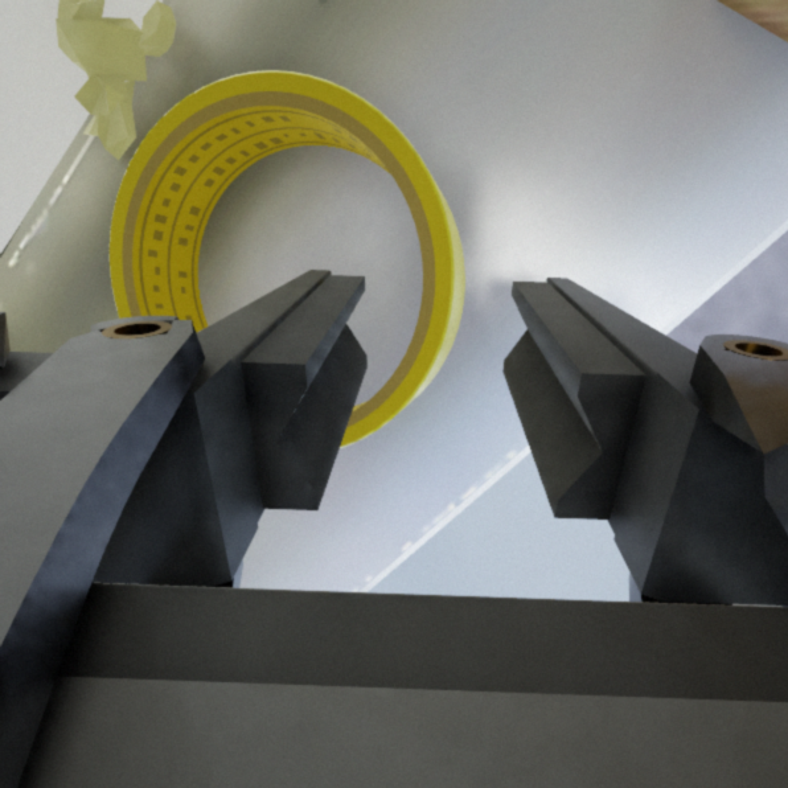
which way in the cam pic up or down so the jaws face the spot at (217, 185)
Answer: Up.
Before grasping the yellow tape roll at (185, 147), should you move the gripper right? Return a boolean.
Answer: False
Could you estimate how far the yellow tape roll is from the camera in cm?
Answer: 12.9cm.
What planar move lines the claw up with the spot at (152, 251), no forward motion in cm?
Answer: Left: 8.3cm and up: 1.1cm.
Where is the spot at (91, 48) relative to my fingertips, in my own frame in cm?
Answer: Left: 9.4cm, up: 6.1cm and forward: 5.4cm.
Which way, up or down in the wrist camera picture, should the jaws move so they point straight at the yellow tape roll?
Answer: Up.
